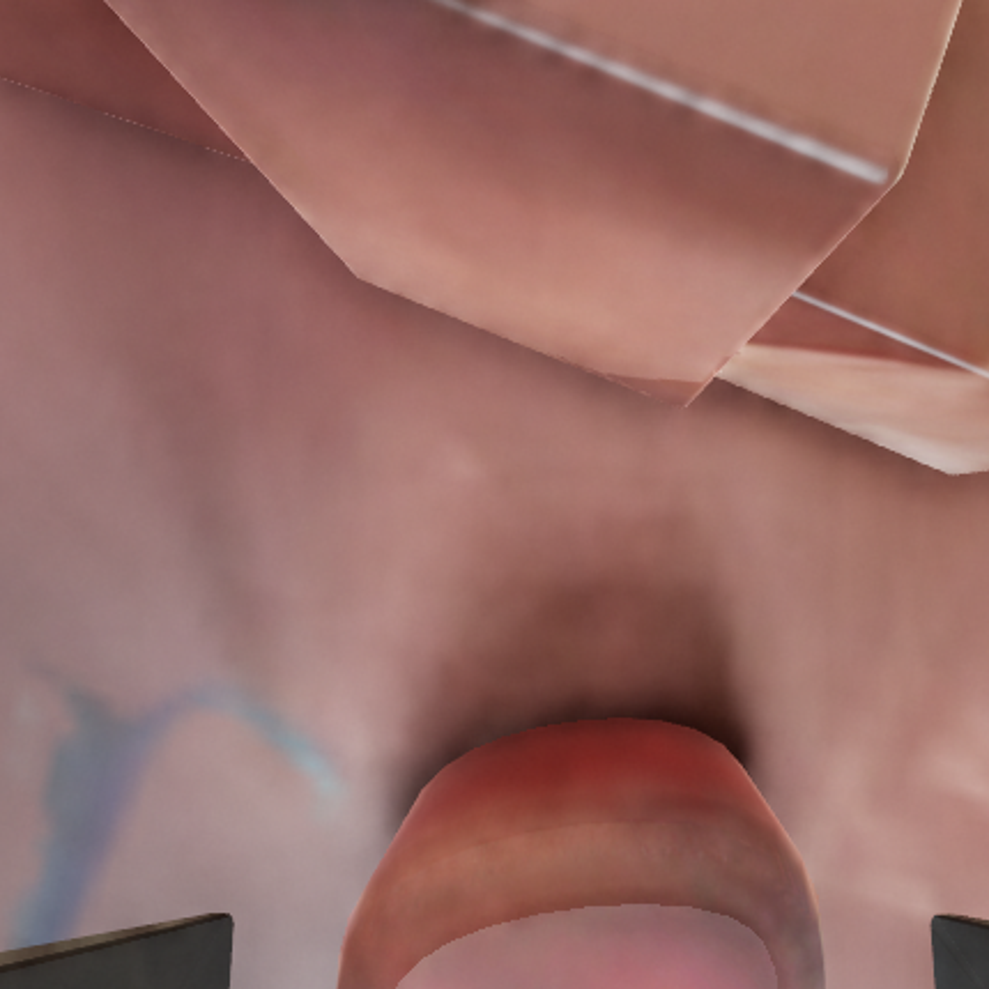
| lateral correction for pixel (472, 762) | left |
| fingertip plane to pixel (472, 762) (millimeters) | 8 |
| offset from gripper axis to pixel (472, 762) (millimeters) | left 16 / up 23 |
